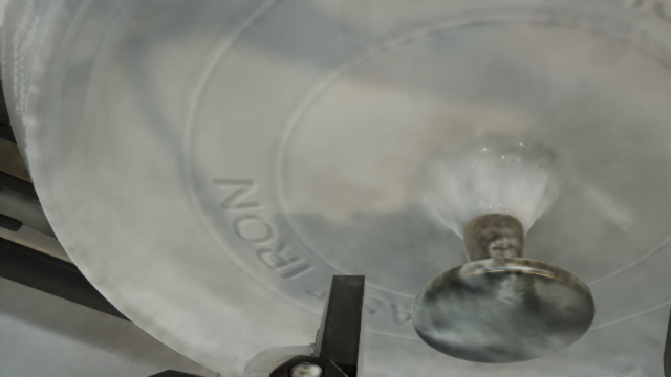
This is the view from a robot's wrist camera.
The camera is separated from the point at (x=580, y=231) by 20.6 centimeters.
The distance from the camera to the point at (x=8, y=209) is 47.5 centimeters.
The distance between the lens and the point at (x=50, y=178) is 18.0 centimeters.
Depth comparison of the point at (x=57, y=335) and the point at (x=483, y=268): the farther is the point at (x=57, y=335).
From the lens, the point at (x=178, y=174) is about 19.6 centimeters away.
